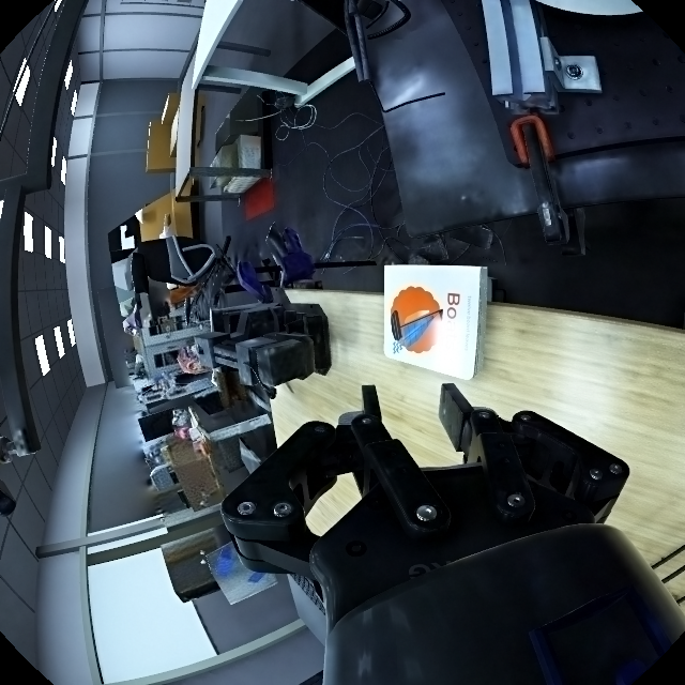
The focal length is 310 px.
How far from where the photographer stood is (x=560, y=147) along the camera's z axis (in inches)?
6.44

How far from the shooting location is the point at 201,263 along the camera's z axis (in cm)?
159.2

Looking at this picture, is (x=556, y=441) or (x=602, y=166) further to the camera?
(x=602, y=166)

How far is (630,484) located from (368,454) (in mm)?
212

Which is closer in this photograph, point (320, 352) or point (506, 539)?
point (506, 539)

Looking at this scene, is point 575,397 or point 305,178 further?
point 305,178

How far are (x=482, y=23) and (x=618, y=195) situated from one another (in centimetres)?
20.7

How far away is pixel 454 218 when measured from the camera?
274 mm

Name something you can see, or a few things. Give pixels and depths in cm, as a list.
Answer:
- white book (432, 326): 25.0 cm

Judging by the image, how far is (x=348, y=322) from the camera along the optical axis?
14.45 inches

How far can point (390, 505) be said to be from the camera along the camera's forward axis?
77 mm

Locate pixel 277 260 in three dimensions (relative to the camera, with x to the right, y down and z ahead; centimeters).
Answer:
(-12.2, -15.5, 56.1)

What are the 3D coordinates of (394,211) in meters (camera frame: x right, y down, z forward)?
(0.218, -0.550, 1.204)

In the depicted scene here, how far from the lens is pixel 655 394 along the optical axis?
0.122 meters

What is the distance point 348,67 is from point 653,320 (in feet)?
5.555

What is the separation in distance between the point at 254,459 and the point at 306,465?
1.085 m

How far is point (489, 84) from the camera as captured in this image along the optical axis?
18.5 cm

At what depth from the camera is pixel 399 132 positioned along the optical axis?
291 millimetres
